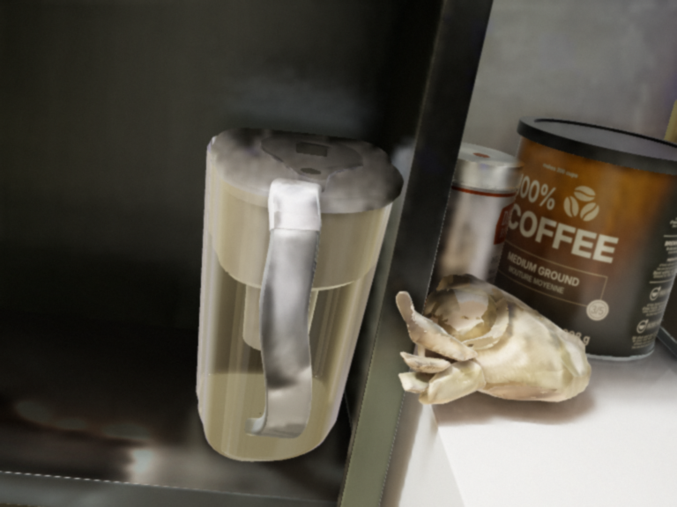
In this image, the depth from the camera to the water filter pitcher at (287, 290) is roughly 609 millimeters.
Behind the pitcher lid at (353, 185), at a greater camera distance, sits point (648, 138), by 186 millimeters.
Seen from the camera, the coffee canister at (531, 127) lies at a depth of 777 millimeters.
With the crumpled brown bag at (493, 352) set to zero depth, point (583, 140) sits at 143 millimeters.
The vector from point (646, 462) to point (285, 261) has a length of 269 millimeters.
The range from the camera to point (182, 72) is 880 millimeters.
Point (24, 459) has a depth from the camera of 690 millimeters.
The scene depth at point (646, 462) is 615 millimeters.
